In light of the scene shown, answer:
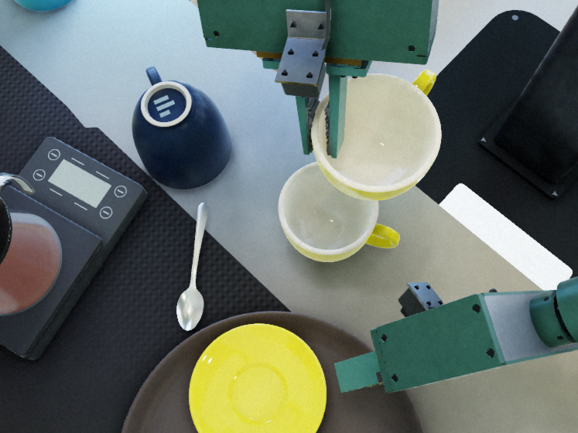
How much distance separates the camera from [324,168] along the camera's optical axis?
0.444 m

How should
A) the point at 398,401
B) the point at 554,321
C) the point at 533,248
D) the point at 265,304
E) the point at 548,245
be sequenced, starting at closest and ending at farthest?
the point at 554,321 → the point at 398,401 → the point at 265,304 → the point at 533,248 → the point at 548,245

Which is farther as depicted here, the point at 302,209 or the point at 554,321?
the point at 302,209

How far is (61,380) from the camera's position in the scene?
0.589 m

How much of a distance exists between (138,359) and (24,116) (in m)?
0.305

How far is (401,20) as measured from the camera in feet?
1.193

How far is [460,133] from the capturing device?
1.159 m

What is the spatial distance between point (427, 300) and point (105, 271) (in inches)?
12.99

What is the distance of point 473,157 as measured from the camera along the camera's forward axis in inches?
44.99

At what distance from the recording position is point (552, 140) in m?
1.005

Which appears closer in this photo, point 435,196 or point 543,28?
point 435,196

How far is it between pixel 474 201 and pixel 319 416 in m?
0.440

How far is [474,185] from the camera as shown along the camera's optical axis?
112.6cm

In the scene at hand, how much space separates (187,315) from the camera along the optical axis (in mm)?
602

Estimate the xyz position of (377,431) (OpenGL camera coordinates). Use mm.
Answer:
(81, -197, -558)

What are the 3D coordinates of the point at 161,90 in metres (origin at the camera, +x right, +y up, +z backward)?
(-0.121, 0.119, -0.578)

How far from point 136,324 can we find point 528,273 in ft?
1.723
